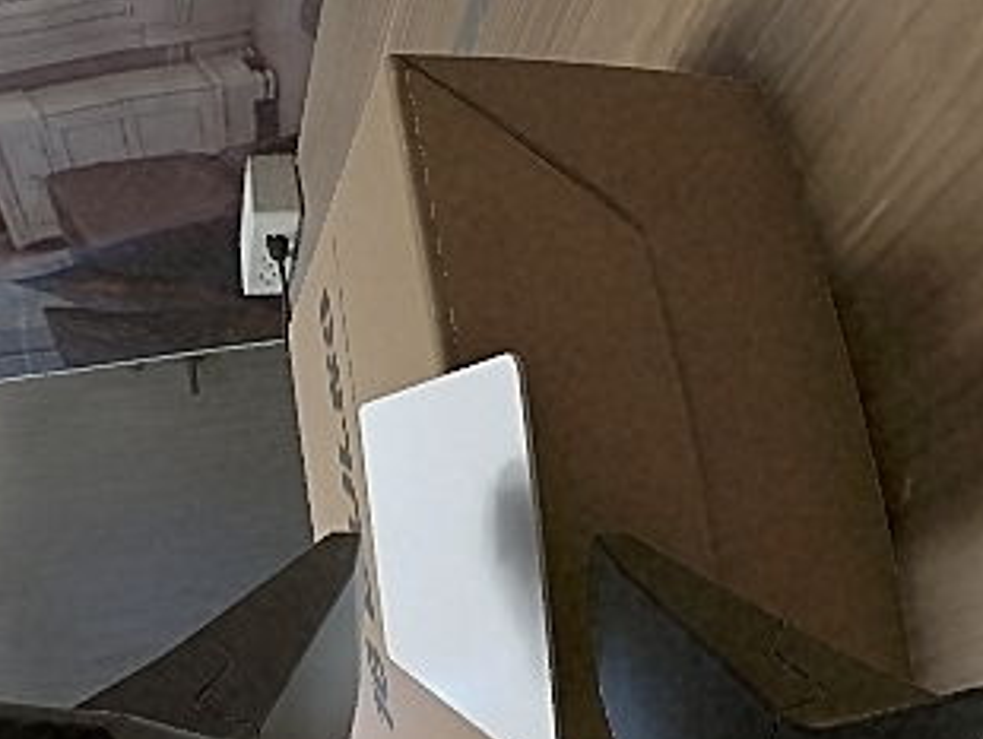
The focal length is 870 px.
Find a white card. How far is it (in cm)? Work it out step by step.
Location: (464, 509)
Edge pixels: (440, 377), (479, 729)
Size in pixels = √((479 - 440)² + (729 - 377)²) = 354 px
Physical size ≈ 5.4 cm
Depth = focal length × physical size / size in pixels = 870 × 5.4 / 354 = 13.3 cm
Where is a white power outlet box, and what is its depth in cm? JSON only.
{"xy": [267, 198], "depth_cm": 74.6}
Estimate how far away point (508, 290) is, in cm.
14.0
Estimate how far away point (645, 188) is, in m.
0.153
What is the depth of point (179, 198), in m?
0.804
